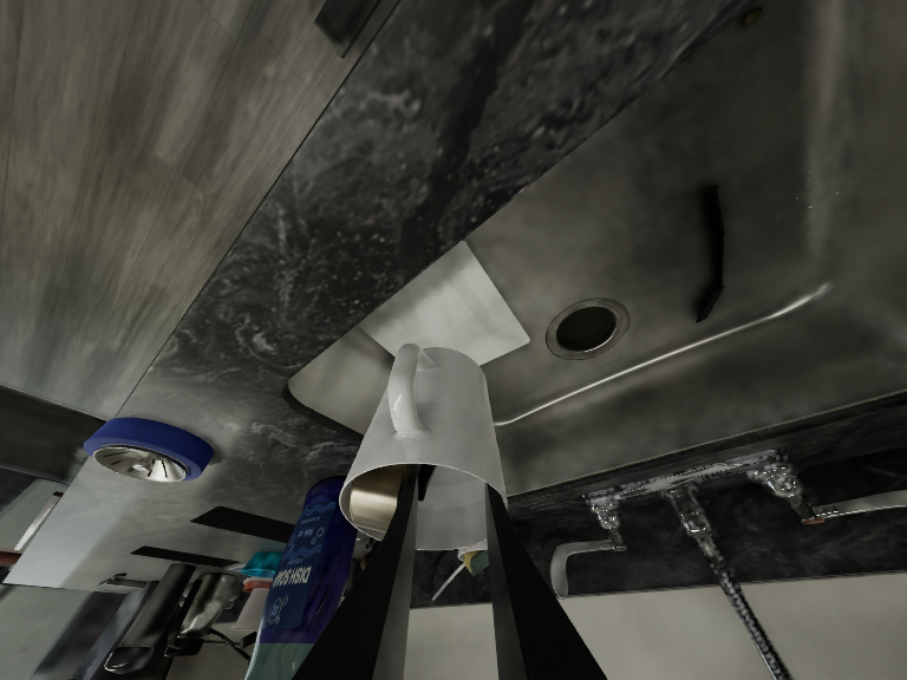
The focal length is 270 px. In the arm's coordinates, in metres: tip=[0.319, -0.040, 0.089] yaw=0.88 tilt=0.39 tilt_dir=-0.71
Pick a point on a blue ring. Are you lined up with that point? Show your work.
Blue ring: pixel (142, 436)
Going straight down, the gripper lands at: (451, 440)
Gap right in the image ≈ -0.319 m
Gap up in the image ≈ -0.132 m
Image right, in the arm's axes = (cos(yaw), sin(yaw)) = (cos(0.88), sin(0.88)) = (0.637, 0.771)
Image up, in the arm's axes = (-sin(yaw), cos(yaw)) = (-0.771, 0.637)
Move = gap right × image right + gap up × image up = -0.319 × (0.637, 0.771) + (-0.132) × (-0.771, 0.637) = (-0.101, -0.330) m
Goal = tip + move = (0.319, -0.040) + (-0.101, -0.330) = (0.218, -0.370) m
Distance to move = √((-0.101)² + (-0.330)²) = 0.345 m
Lined up (within 0.02 m)? 0.345 ≥ 0.02, so no
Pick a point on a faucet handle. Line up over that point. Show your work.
Faucet handle: pixel (840, 508)
Going straight down, the gripper lands at: (451, 440)
Gap right in the image ≈ 0.395 m
Gap up in the image ≈ -0.186 m
Image right, in the arm's axes = (cos(yaw), sin(yaw)) = (cos(0.88), sin(0.88)) = (0.637, 0.771)
Image up, in the arm's axes = (-sin(yaw), cos(yaw)) = (-0.771, 0.637)
Move = gap right × image right + gap up × image up = 0.395 × (0.637, 0.771) + (-0.186) × (-0.771, 0.637) = (0.395, 0.186) m
Goal = tip + move = (0.319, -0.040) + (0.395, 0.186) = (0.714, 0.146) m
Distance to move = √(0.395² + 0.186²) = 0.437 m
Lined up before the move (within 0.02 m)? 0.437 ≥ 0.02, so no
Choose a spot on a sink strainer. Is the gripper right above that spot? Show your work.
Sink strainer: pixel (141, 457)
Going straight down, the gripper lands at: (451, 440)
Gap right in the image ≈ -0.363 m
Gap up in the image ≈ -0.186 m
Image right, in the arm's axes = (cos(yaw), sin(yaw)) = (cos(0.88), sin(0.88)) = (0.637, 0.771)
Image up, in the arm's axes = (-sin(yaw), cos(yaw)) = (-0.771, 0.637)
Move = gap right × image right + gap up × image up = -0.363 × (0.637, 0.771) + (-0.186) × (-0.771, 0.637) = (-0.088, -0.398) m
Goal = tip + move = (0.319, -0.040) + (-0.088, -0.398) = (0.231, -0.438) m
Distance to move = √((-0.088)² + (-0.398)²) = 0.408 m
Lined up (within 0.02 m)? 0.408 ≥ 0.02, so no
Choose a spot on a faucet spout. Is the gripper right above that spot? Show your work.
Faucet spout: pixel (769, 652)
Going straight down, the gripper lands at: (451, 440)
Gap right in the image ≈ 0.302 m
Gap up in the image ≈ -0.268 m
Image right, in the arm's axes = (cos(yaw), sin(yaw)) = (cos(0.88), sin(0.88)) = (0.637, 0.771)
Image up, in the arm's axes = (-sin(yaw), cos(yaw)) = (-0.771, 0.637)
Move = gap right × image right + gap up × image up = 0.302 × (0.637, 0.771) + (-0.268) × (-0.771, 0.637) = (0.399, 0.062) m
Goal = tip + move = (0.319, -0.040) + (0.399, 0.062) = (0.718, 0.022) m
Distance to move = √(0.399² + 0.062²) = 0.404 m
Lined up (within 0.02 m)? 0.404 ≥ 0.02, so no
